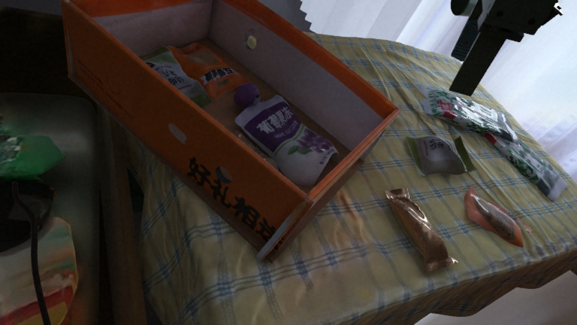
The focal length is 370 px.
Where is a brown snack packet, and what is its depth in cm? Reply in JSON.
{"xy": [420, 226], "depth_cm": 34.4}
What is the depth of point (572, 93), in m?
0.771
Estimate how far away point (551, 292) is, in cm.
66.2
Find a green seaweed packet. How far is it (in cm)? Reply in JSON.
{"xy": [478, 114], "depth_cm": 55.6}
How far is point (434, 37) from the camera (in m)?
1.186
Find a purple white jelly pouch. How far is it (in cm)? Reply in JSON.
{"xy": [281, 138], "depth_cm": 35.1}
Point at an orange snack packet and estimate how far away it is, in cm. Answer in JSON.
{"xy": [478, 211], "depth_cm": 41.1}
